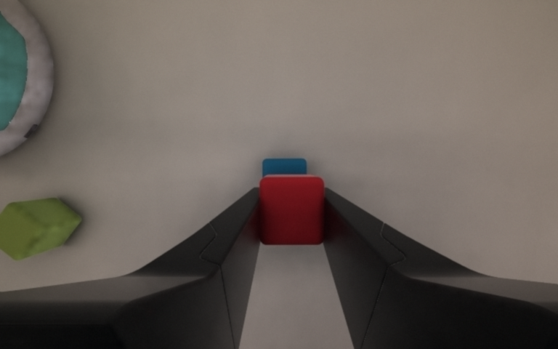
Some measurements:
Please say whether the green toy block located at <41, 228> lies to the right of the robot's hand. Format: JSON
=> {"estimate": false}
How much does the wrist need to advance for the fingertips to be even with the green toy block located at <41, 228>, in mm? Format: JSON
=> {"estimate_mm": 15}
